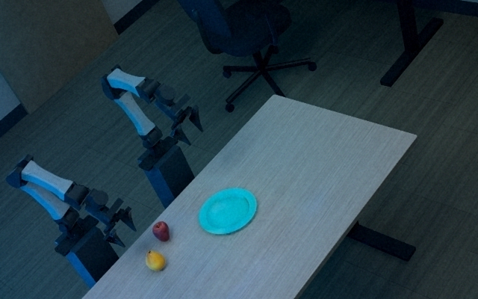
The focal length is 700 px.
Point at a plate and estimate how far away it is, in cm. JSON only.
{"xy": [240, 211], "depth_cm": 280.0}
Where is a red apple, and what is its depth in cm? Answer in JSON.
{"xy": [163, 233], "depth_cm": 276.4}
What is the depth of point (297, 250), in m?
2.577
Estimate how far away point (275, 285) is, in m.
2.494
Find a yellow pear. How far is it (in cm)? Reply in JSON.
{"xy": [158, 264], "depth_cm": 267.6}
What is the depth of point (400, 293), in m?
3.105
